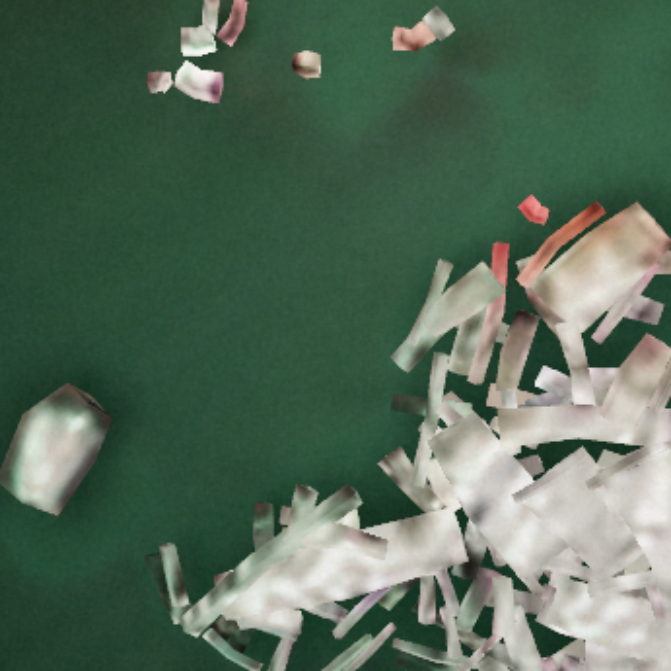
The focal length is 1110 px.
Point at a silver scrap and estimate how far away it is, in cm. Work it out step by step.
Pixel: (49, 459)
Edges: (15, 431), (93, 462)
Apparent span = √((93 − 15)² + (462 − 431)²) = 84 px
Real span ≈ 1.1 cm
Depth = focal length × real span ÷ apparent span = 1110 × 1.1 ÷ 84 = 14.5 cm
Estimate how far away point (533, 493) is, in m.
0.134
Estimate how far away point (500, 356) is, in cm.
14.0
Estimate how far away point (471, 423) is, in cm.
13.5
